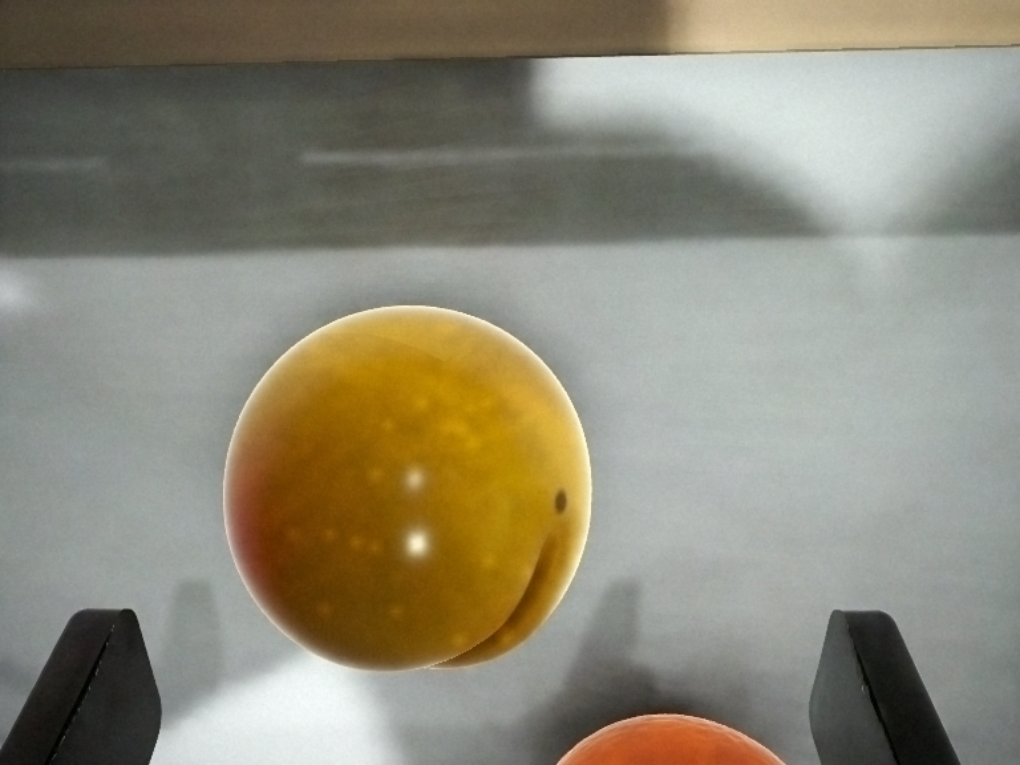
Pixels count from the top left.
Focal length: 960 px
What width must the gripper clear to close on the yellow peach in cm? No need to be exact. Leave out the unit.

6

